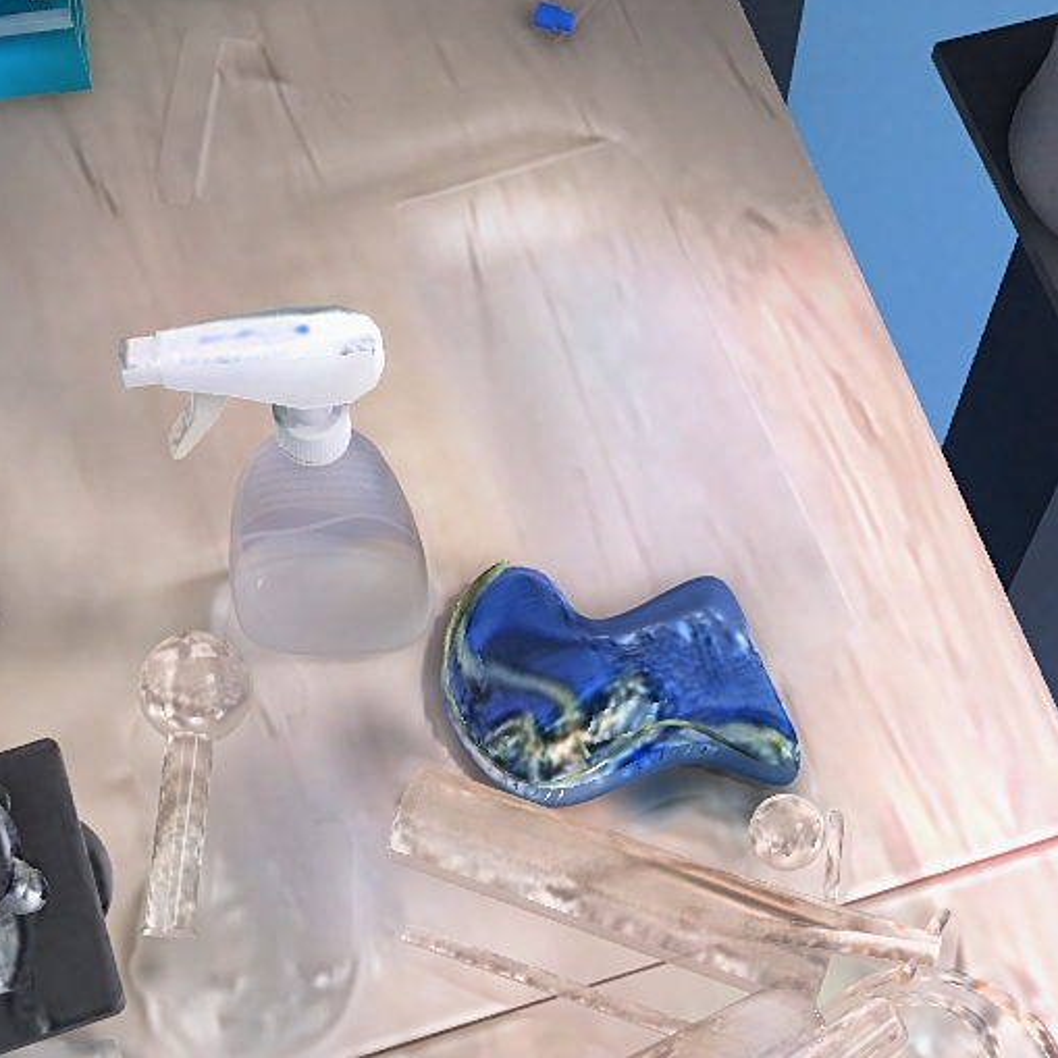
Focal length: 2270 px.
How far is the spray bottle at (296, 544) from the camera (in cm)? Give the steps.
Actual size ≈ 7.7 cm
Endpoints: (228, 548), (419, 538)
Size in pixels = √((419 - 228)² + (548 - 538)²) = 191 px
Distance from the camera = focal length × actual size / size in pixels = 2270 × 7.7 / 191 = 91.5 cm
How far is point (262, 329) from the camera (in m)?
0.788
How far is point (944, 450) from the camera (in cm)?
148.5
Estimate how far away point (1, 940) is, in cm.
82.1
